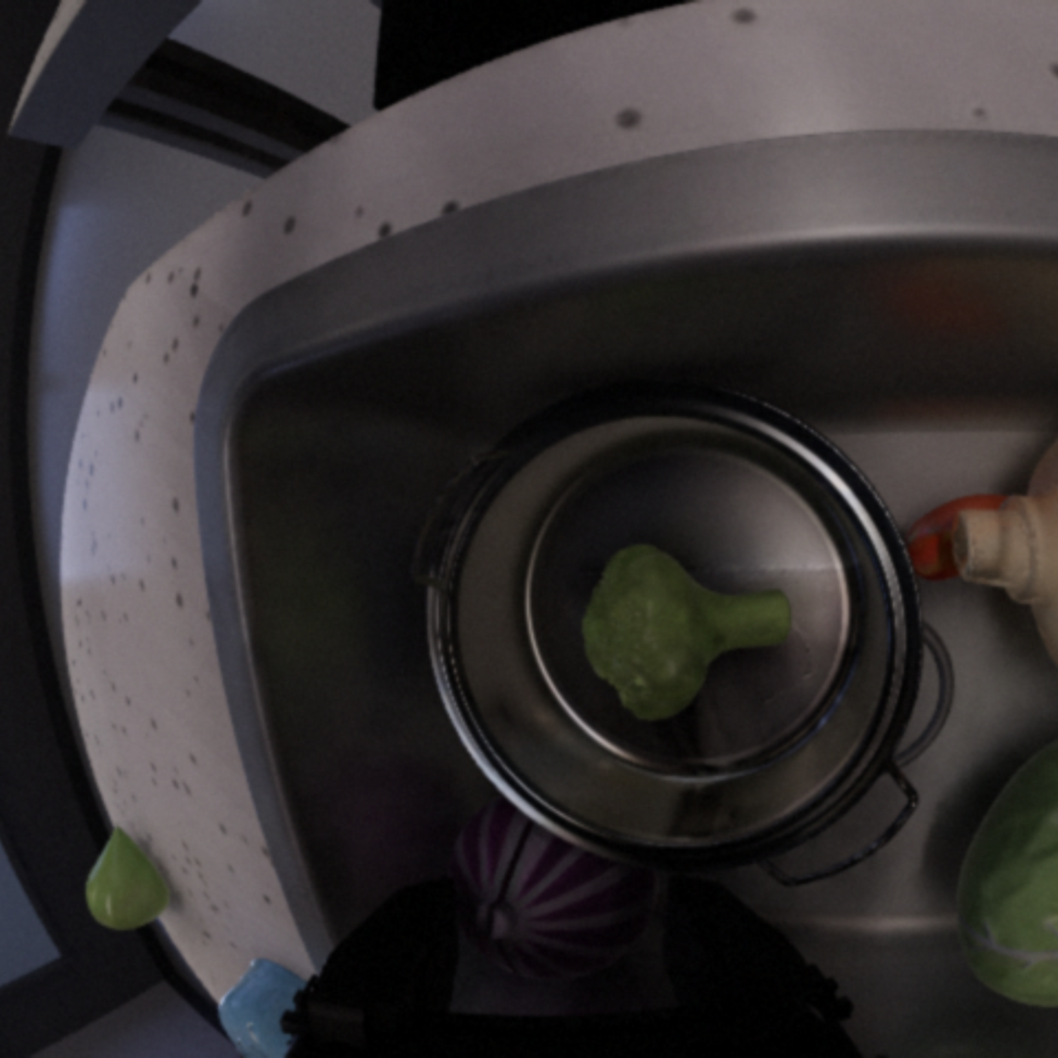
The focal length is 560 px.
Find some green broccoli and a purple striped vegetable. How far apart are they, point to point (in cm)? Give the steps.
Green broccoli: pixel (655, 671), depth ≈ 9.6 cm
Purple striped vegetable: pixel (552, 929), depth ≈ 10.1 cm
Difference across the image ≈ 6.4 cm
Depth difference = 10.1 - 9.6 = 0.5 cm
Straight-line distance = √(difference across the image² + depth difference²) = √(6.4² + 0.5²) = 6.4 cm
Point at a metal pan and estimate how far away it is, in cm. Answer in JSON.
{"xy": [532, 576], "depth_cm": 14.2}
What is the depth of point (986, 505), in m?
0.085
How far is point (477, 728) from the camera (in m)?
0.120
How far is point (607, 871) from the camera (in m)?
0.109
